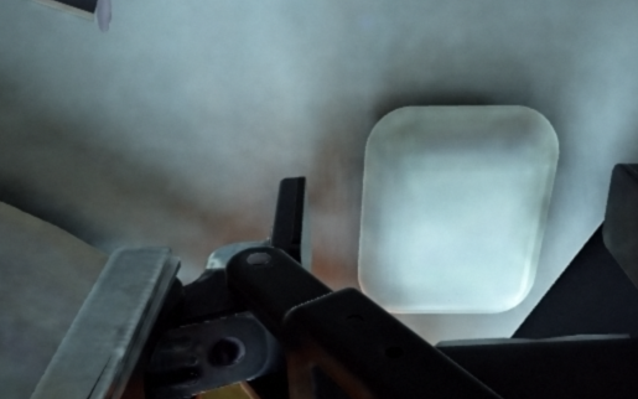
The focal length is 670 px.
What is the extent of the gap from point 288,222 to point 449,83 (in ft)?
0.181

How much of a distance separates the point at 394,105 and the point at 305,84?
2.2 cm

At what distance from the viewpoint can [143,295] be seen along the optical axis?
103 millimetres

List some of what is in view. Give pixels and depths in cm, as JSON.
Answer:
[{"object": "small white case", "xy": [487, 195], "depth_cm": 14.9}]

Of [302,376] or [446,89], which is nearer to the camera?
[302,376]

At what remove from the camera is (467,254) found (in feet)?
0.509

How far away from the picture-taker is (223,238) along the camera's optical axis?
180 mm

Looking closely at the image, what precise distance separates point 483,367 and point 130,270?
2.26 inches

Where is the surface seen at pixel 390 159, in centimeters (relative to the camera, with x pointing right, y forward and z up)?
(1.6, 14.8, 0.9)

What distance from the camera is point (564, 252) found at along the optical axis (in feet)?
0.583

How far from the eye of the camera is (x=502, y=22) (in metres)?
0.154

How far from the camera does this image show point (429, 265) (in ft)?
0.514

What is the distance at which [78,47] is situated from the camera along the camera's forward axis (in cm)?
16.1

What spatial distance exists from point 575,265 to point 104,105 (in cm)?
13.3

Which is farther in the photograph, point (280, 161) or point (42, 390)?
point (280, 161)

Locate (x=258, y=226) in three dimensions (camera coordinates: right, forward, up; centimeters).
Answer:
(-1.6, 17.8, -0.7)

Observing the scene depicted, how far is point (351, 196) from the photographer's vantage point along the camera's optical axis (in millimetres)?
174
